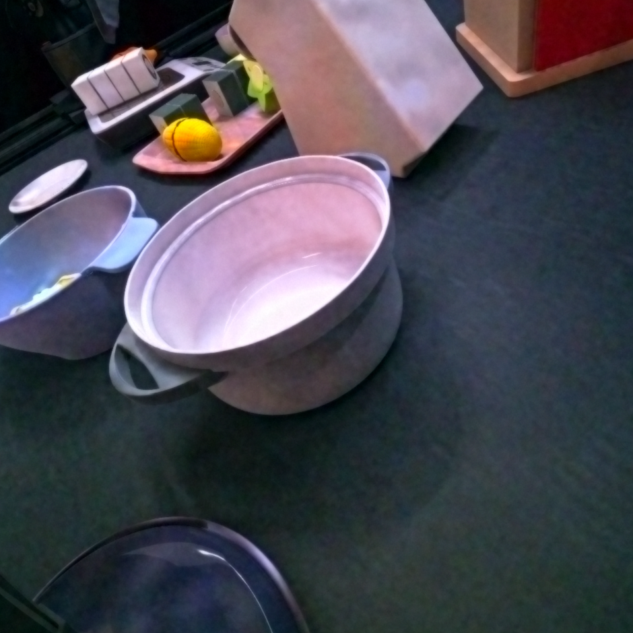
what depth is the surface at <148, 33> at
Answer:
80.4 cm
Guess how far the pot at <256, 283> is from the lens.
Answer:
23.2 cm
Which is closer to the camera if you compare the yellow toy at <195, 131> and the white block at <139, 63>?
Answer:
The yellow toy
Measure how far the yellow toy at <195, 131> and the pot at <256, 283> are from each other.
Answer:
18.9 cm
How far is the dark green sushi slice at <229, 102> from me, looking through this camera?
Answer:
42.1 cm
